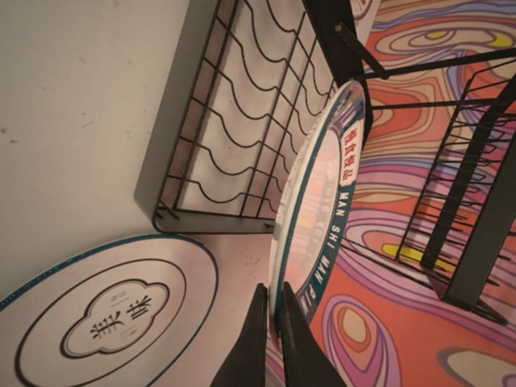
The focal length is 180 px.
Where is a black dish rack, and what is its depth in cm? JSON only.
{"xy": [490, 227], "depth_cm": 14.4}
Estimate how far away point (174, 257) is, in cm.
20.0
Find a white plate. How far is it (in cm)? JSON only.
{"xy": [316, 174], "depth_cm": 14.2}
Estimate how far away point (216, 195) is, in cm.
23.0
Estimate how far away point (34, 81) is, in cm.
10.7
